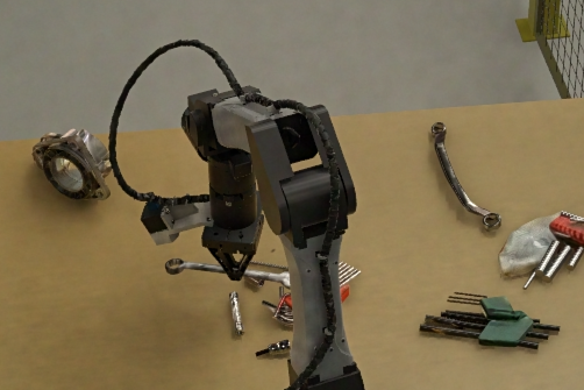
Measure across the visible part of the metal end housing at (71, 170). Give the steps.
Real size ~ 9.1 cm
Endpoints: (71, 129), (71, 199)
Size in the image = 199 - 129 = 70 px
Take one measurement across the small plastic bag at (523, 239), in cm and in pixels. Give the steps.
Real size ~ 5.3 cm
Endpoints: (511, 232), (545, 252)
Size in the image = sqrt((545 - 511)**2 + (252 - 232)**2) = 39 px
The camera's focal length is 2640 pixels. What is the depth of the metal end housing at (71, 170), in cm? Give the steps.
Depth = focal length * real size / size in the image = 2640 * 9.1 / 70 = 343.2 cm
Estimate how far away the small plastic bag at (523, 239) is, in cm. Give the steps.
Depth = focal length * real size / size in the image = 2640 * 5.3 / 39 = 358.8 cm
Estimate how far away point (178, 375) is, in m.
3.226
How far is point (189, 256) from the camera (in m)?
3.378
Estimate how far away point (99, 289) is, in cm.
333.6
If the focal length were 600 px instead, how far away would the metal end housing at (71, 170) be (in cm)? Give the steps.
Depth = focal length * real size / size in the image = 600 * 9.1 / 70 = 78.0 cm
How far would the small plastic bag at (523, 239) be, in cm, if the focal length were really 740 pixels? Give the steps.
Depth = focal length * real size / size in the image = 740 * 5.3 / 39 = 100.6 cm
